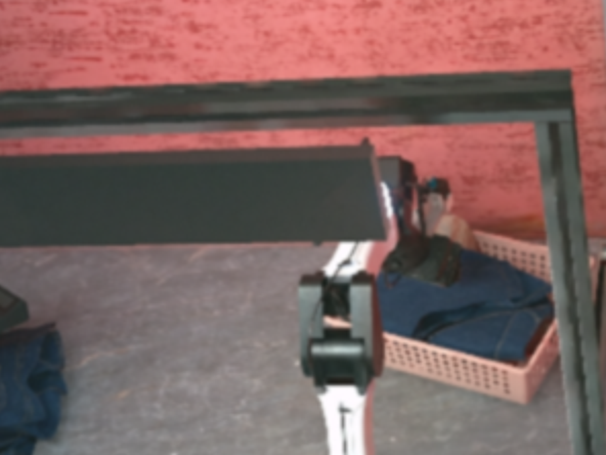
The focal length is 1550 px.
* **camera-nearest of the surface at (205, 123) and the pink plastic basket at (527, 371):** surface at (205, 123)
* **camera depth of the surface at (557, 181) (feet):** 4.0
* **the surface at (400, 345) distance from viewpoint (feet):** 7.6
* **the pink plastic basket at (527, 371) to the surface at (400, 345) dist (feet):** 0.7
